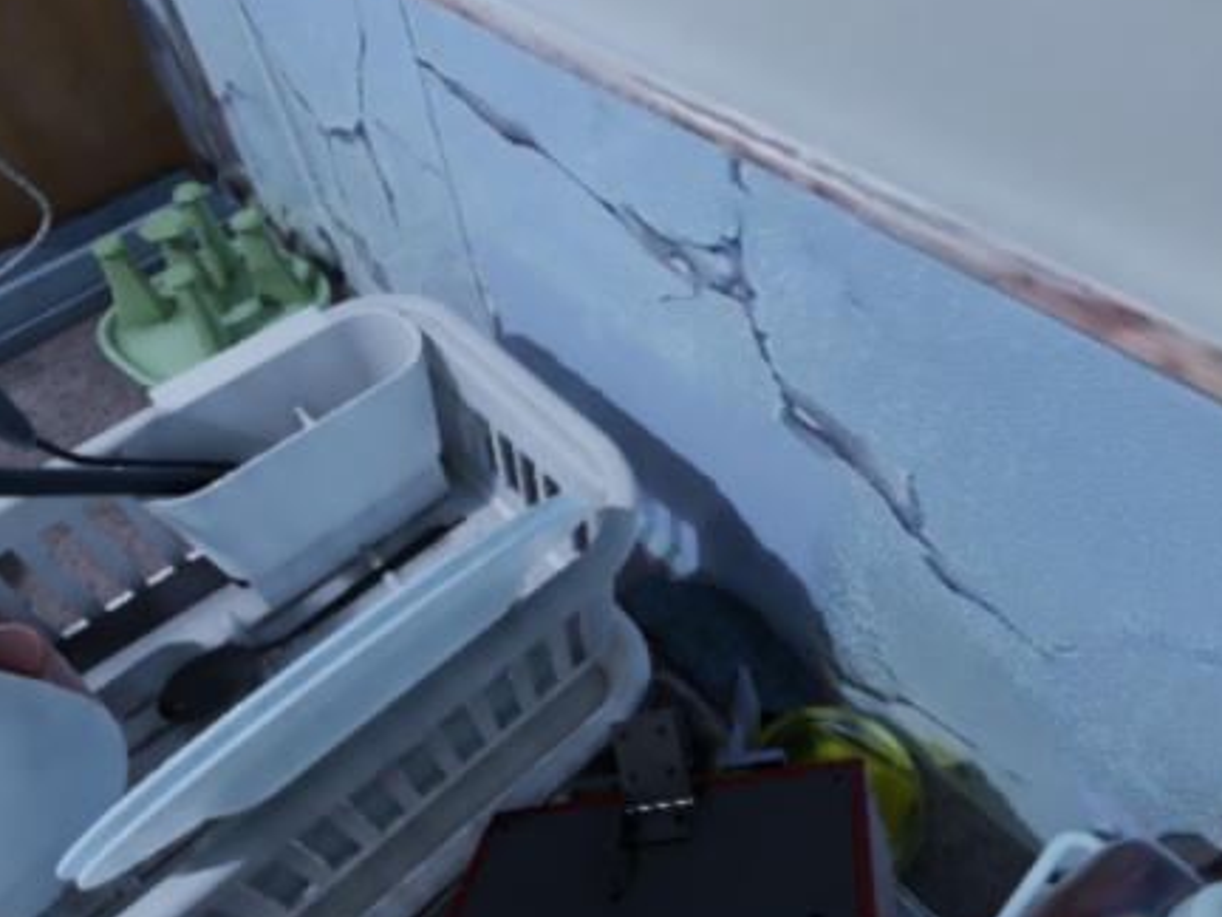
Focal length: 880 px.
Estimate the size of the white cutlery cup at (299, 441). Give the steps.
Actual size ~ 13.5 cm
Opposite edges: (172, 526), (424, 358)
Size in pixels = sqrt((424 - 172)**2 + (526 - 358)**2) = 303 px
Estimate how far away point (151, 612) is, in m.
0.462
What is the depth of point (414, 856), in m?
0.417
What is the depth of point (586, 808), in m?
0.360
